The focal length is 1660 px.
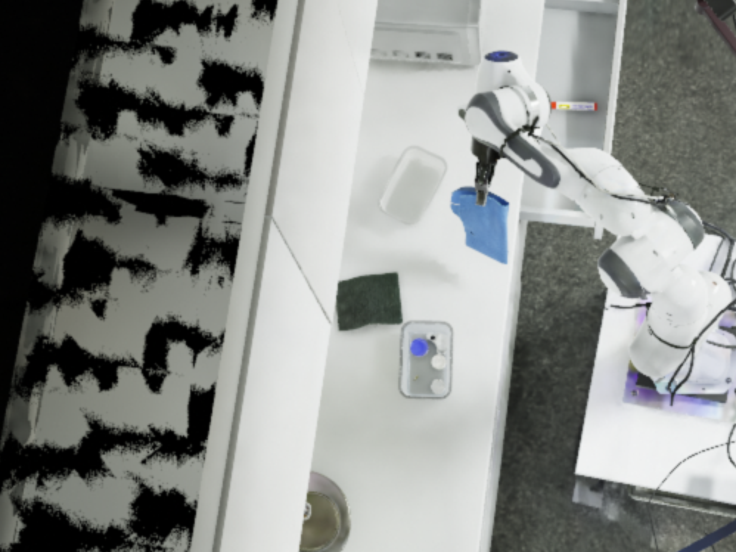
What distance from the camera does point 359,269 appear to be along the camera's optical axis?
375.5 centimetres

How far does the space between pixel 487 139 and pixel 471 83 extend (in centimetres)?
62.5

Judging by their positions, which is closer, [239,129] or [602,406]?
[239,129]

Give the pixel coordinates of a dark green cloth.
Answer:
(375, 309)

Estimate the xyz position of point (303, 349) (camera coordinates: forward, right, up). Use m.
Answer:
(2.783, -0.109, -0.122)

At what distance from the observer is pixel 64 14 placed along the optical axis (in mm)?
4966

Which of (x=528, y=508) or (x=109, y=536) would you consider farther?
(x=528, y=508)

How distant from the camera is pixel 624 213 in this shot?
3082mm

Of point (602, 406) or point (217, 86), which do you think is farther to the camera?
point (602, 406)

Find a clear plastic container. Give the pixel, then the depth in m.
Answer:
[410,194], 3.784 m

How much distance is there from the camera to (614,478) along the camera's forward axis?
373.9 centimetres

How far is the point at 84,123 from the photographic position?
7.873ft

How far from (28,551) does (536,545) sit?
249.7cm

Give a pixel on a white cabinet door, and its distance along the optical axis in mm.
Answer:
[314,195], 2727 mm

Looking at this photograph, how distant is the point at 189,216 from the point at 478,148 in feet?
3.77

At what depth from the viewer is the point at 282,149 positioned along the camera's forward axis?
2399mm

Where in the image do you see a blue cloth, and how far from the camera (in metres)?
(485, 232), 3.593 metres

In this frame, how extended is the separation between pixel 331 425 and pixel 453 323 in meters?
0.35

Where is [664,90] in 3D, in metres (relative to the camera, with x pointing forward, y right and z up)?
(4.727, 0.844, 0.527)

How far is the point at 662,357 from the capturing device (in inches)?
132.66

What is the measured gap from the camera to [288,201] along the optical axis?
2.49 meters
